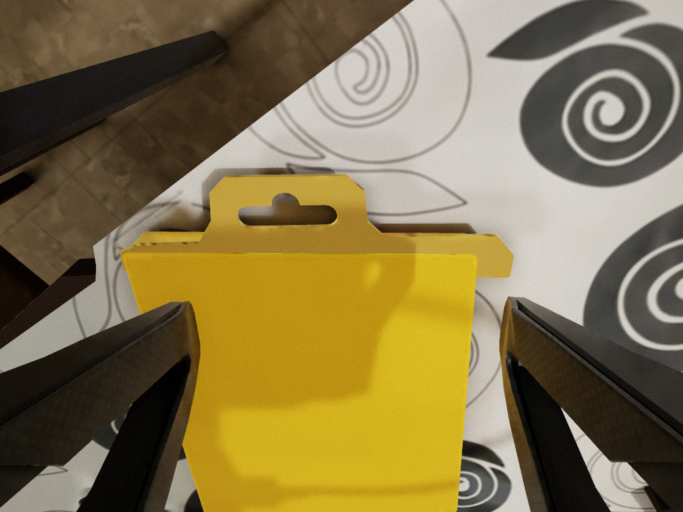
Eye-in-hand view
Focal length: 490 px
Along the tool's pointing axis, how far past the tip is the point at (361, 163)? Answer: Roughly 5.6 centimeters.
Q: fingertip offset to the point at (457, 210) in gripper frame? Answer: Right 3.2 centimeters; up 0.4 centimeters; forward 5.6 centimeters.
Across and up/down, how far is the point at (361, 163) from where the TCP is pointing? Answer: Right 0.1 centimeters; up 1.9 centimeters.
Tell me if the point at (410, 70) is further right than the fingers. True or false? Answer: True.
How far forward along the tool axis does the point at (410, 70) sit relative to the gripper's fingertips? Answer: Roughly 5.6 centimeters.
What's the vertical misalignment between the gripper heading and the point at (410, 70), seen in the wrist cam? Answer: Up 4.6 centimeters.
